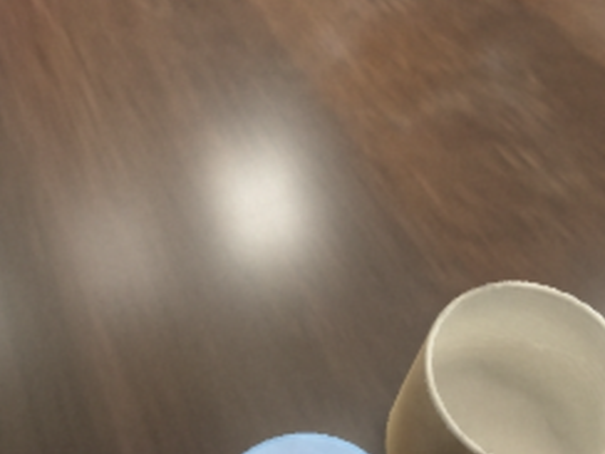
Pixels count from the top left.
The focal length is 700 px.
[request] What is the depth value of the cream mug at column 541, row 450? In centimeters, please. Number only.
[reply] 32.4
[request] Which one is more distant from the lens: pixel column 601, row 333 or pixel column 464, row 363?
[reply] pixel column 464, row 363
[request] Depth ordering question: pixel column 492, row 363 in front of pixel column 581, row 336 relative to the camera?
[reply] No.
